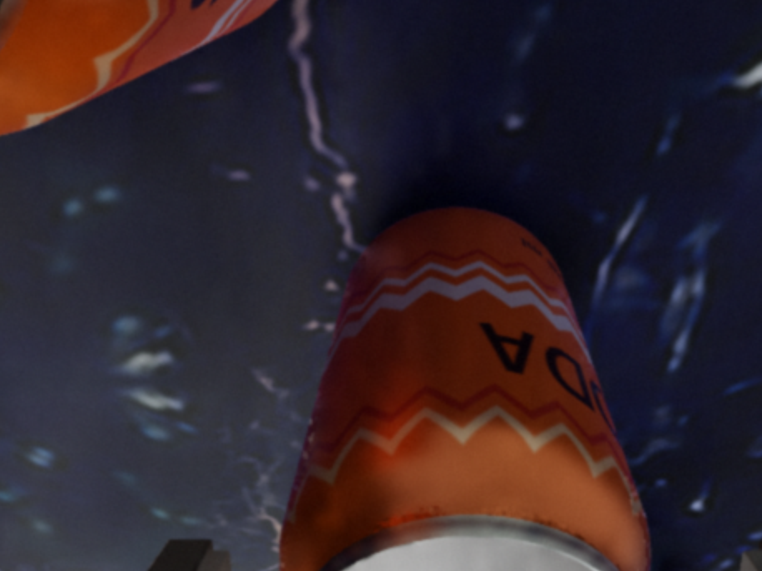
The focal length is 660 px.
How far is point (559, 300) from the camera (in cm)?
15.7
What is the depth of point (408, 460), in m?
0.10
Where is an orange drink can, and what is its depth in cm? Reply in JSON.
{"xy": [431, 498], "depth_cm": 9.6}
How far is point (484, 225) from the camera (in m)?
0.17
